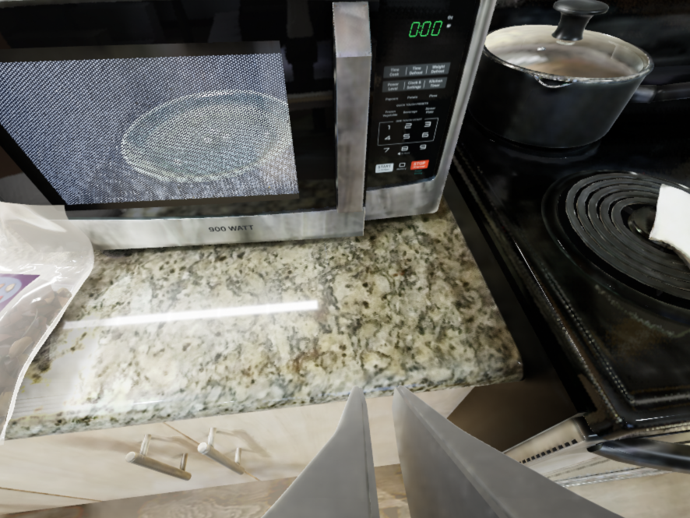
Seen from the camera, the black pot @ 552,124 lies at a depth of forty-one centimetres.
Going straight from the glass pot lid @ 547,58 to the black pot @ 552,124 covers eight centimetres.
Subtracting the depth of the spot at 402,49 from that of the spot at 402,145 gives seven centimetres.
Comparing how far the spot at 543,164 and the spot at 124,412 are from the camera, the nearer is the spot at 124,412.
